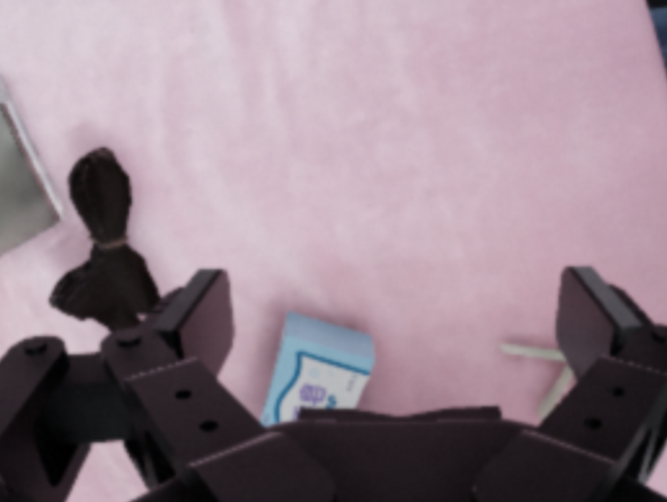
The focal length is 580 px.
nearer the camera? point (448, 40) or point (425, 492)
point (425, 492)
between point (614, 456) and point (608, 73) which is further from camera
point (608, 73)
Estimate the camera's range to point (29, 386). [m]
0.088 meters
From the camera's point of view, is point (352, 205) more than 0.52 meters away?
no
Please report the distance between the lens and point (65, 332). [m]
0.441 meters
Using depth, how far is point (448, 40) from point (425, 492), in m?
0.317 meters
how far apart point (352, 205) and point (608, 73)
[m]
0.190 meters
